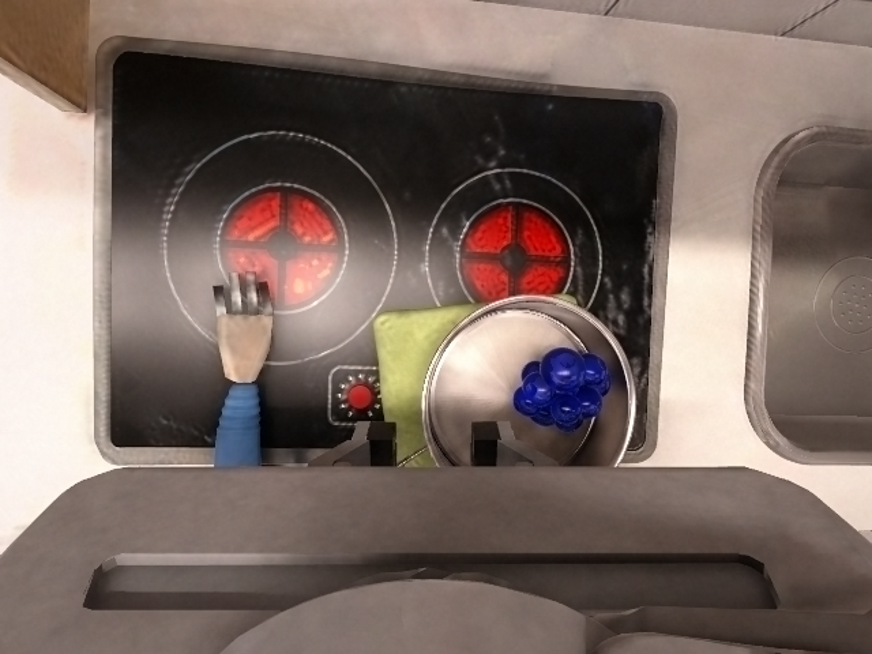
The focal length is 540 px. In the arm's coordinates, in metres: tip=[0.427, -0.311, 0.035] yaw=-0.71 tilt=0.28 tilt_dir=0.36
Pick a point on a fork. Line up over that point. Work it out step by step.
Fork: pixel (245, 338)
Spot straight below the gripper: (425, 420)
Error right in the image ≈ -0.081 m
Error up in the image ≈ 0.034 m
Image right, in the arm's axes = (cos(yaw), sin(yaw)) = (cos(-0.71), sin(-0.71)) = (0.758, -0.652)
Image up, in the arm's axes = (-sin(yaw), cos(yaw)) = (0.652, 0.758)
Move = error right × image right + error up × image up = -0.081 × (0.758, -0.652) + 0.034 × (0.652, 0.758) = (-0.039, 0.079) m
Target = tip + move = (0.427, -0.311) + (-0.039, 0.079) = (0.388, -0.232) m
Distance to move = √((-0.039)² + 0.079²) = 0.088 m
Already lined up (within 0.02 m)? 0.088 ≥ 0.02, so no
